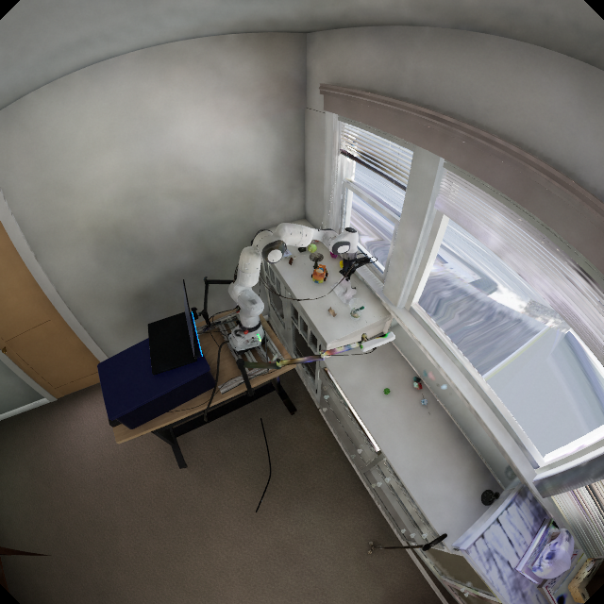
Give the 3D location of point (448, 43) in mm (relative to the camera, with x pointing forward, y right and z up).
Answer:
(627, 531, 934)

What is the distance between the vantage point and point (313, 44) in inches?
49.13

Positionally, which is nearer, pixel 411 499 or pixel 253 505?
pixel 411 499

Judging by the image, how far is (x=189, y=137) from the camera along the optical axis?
1.452 meters

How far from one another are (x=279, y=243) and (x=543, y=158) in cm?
111.1

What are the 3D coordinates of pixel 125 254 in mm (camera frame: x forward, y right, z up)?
(1748, -1258, 341)

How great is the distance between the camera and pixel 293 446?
209.2 centimetres

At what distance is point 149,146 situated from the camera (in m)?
1.366

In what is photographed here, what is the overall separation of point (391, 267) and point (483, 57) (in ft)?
3.687

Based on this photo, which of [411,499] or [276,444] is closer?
[411,499]

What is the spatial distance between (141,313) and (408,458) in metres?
2.225

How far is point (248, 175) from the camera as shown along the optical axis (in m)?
1.827

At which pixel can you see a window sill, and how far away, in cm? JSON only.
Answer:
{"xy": [439, 357], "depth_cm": 133.7}

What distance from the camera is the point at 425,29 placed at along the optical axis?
0.662 m

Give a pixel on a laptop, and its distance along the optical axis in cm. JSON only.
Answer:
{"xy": [181, 347], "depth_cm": 144.6}

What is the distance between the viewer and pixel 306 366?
2.258 m

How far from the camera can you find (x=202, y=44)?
1.072 meters

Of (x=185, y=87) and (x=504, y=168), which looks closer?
(x=504, y=168)

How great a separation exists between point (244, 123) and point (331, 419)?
2.191 meters
